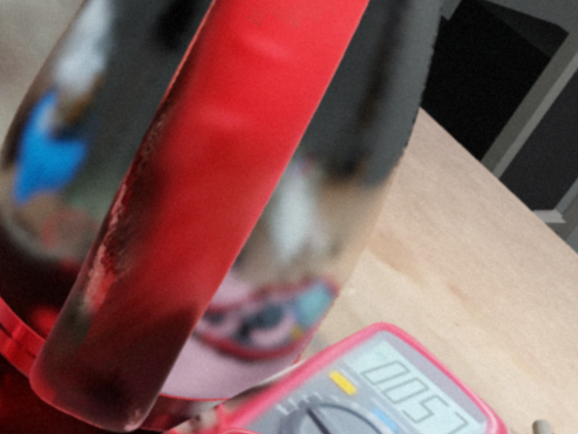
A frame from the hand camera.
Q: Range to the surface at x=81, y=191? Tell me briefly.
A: In camera coordinates, the surface at x=81, y=191 has a depth of 30.0 cm.
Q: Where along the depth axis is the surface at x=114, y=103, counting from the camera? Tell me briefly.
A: Measured from the camera, the surface at x=114, y=103 is 29.1 cm away.
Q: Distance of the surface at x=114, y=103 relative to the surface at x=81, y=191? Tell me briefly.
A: The surface at x=81, y=191 and the surface at x=114, y=103 are 3.3 cm apart.
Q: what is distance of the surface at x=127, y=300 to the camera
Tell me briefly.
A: The z-distance from the camera to the surface at x=127, y=300 is 22.7 cm.
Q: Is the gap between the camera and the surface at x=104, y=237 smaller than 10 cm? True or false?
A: false
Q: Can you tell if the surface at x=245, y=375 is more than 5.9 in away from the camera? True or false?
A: true
